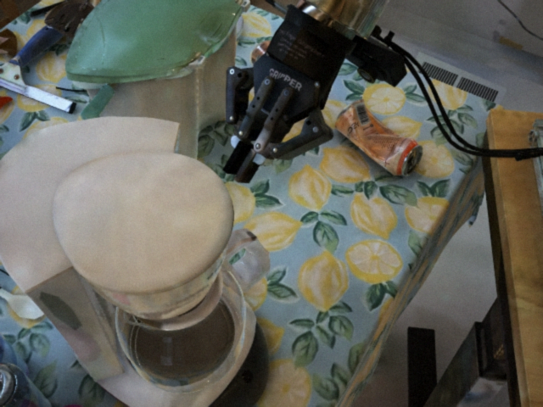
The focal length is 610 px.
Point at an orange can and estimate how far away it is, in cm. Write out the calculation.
Position in the image: (389, 146)
Edge pixels: (342, 109), (416, 167)
Span in the image = √((416 - 342)² + (167 - 109)²) = 94 px
True span ≈ 15.0 cm
Distance = focal length · true span / span in the image = 610 · 15.0 / 94 = 97.3 cm
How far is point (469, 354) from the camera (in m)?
1.013
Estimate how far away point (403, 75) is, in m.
0.636
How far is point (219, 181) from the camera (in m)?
0.570
